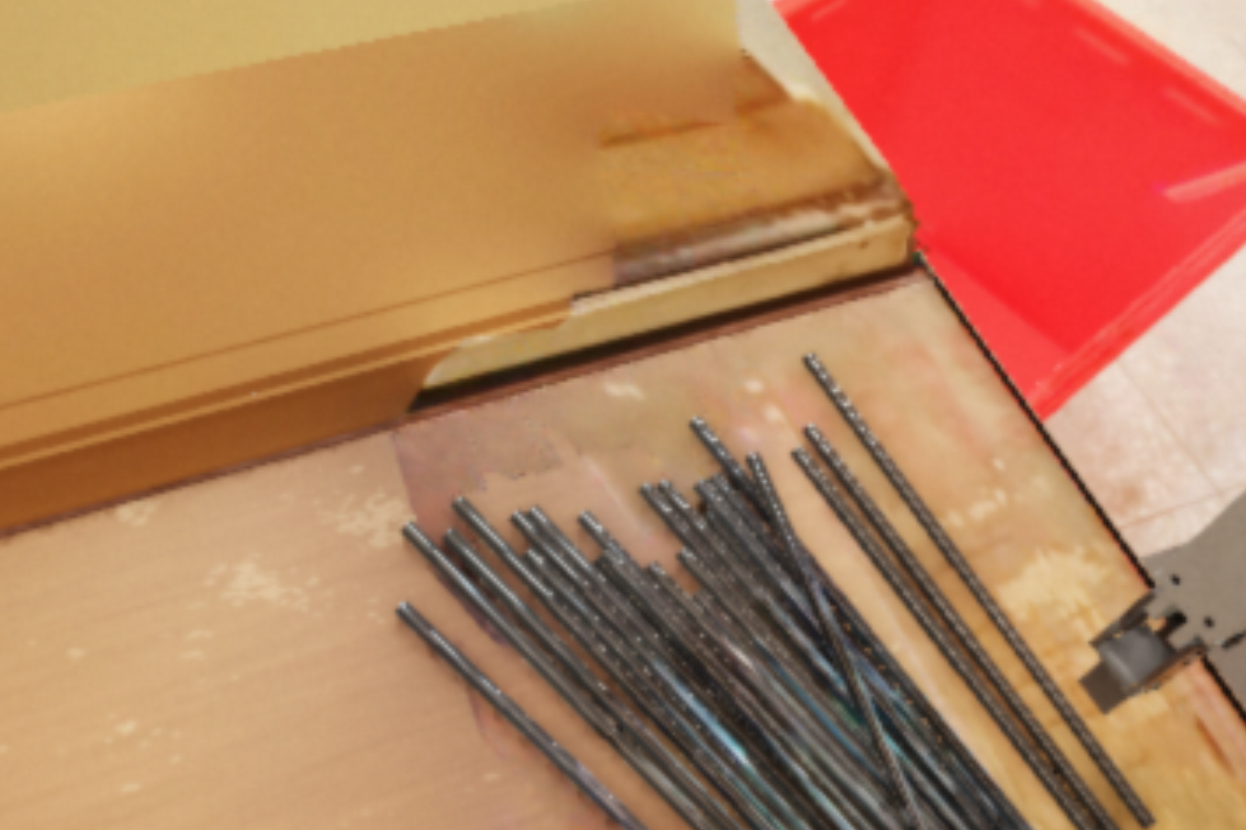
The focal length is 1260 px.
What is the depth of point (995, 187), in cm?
167.4
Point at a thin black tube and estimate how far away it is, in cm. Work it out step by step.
Location: (862, 436)
Edge pixels: (805, 353), (1150, 826)
Apparent size = sqrt((1150 - 805)**2 + (826 - 353)**2) = 585 px
Real size ~ 35.4 cm
Depth = focal length * real size / apparent size = 1260 * 35.4 / 585 = 76.2 cm
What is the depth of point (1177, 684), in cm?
75.4
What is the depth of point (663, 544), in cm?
77.2
